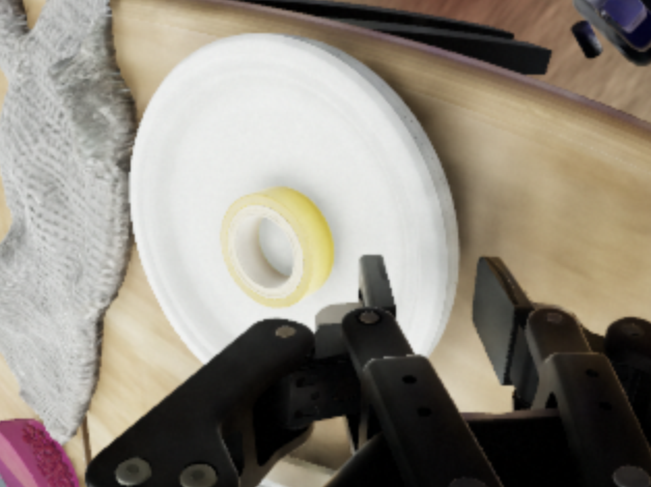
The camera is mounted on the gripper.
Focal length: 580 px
What distance is the grey knitted cloth at (83, 141) from the camera at?
[A] 0.41 m
[B] 0.26 m
[C] 0.16 m
[D] 0.10 m
[B]
Quick one: depth of the surface at (316, 413)?
[A] 0.19 m
[B] 0.12 m
[B]
For the pink bowl at (25, 473) and the surface at (204, 320), whose distance to the camera is larger?
[A] the pink bowl at (25, 473)
[B] the surface at (204, 320)
[A]
Which of these is closer to the viewer: the surface at (264, 313) or the surface at (330, 117)?
[A] the surface at (330, 117)
[B] the surface at (264, 313)
[A]
How far does the camera sit from the surface at (139, 181)?
[A] 0.25 m
[B] 0.69 m
[C] 0.15 m
[D] 0.41 m
[A]
For this image, is the surface at (264, 96) less than 0.5 m away from the camera?
[A] No
[B] Yes
[B]
